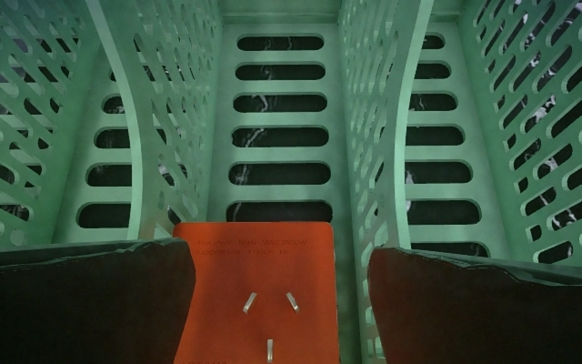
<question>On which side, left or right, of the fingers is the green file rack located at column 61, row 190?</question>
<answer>Left</answer>
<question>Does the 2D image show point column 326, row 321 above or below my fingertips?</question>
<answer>Below</answer>
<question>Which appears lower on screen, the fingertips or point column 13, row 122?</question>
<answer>The fingertips</answer>
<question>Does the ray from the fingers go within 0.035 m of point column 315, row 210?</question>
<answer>Nope</answer>
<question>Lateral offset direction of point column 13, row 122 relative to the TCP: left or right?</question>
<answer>Left</answer>
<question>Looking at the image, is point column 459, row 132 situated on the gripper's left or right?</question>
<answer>Right</answer>
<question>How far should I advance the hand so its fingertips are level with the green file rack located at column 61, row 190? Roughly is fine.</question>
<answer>0.11 m</answer>
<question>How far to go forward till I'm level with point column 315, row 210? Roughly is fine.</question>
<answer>0.11 m</answer>
